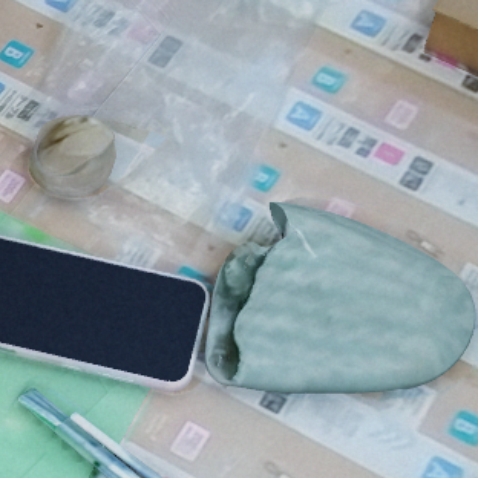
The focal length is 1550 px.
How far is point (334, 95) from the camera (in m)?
1.05
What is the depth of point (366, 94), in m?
1.06
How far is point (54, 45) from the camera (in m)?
1.06
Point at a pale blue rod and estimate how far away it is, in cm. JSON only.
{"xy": [80, 423], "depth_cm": 90.7}
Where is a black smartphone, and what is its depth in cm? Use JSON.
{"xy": [22, 294], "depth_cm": 94.6}
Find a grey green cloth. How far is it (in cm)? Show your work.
Position in the image: (377, 316)
Endpoints: (213, 286), (474, 328)
Size in pixels = sqrt((474 - 213)^2 + (328 - 286)^2) = 264 px
True size ≈ 16.3 cm
Depth = focal length * true size / size in pixels = 1550 * 16.3 / 264 = 95.7 cm
